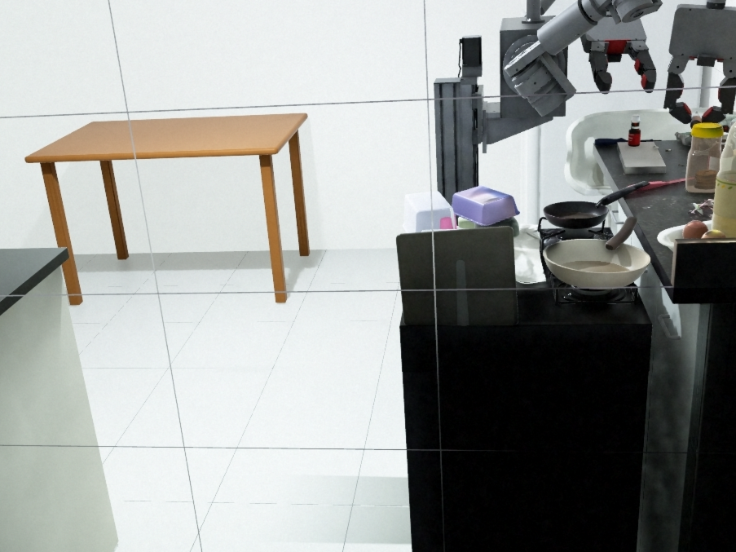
The distance between the lens and the black frying pan at (581, 211) is 2.04 metres.
Seen from the camera, the light grey board at (643, 162) lies at a depth of 2.22 metres.
Of the purple box at (471, 206) and the cream frying pan at (577, 268), the lower depth value goes to the cream frying pan.
The camera is separated from the spot at (725, 67) by 2.08 metres.
The spot at (700, 73) is farther from the camera than the spot at (389, 486) by 0.80 metres.
The z-distance from the camera to the spot at (253, 465) is 2.92 metres.
In this image, the depth of the spot at (1, 543) is roughly 1.95 metres.
Looking through the camera, the spot at (715, 2) is about 2.02 metres away.
